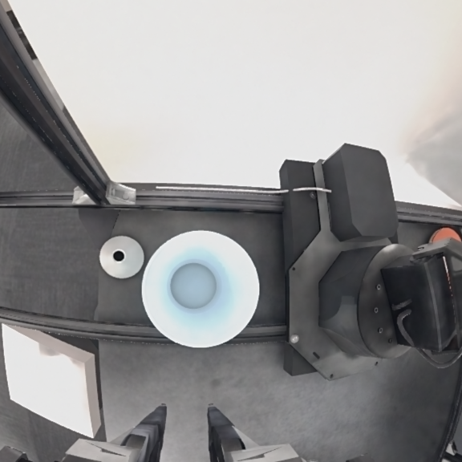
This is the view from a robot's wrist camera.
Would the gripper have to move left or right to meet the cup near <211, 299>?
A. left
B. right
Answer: B.
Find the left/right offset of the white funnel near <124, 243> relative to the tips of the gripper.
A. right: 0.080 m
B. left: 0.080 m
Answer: B.
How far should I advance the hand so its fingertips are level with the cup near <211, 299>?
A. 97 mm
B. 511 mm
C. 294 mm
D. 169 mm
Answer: D.
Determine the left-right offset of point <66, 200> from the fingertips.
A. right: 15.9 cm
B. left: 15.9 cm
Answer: B.
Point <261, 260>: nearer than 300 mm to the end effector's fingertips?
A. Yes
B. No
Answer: A.
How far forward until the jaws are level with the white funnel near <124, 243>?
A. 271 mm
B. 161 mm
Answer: B.
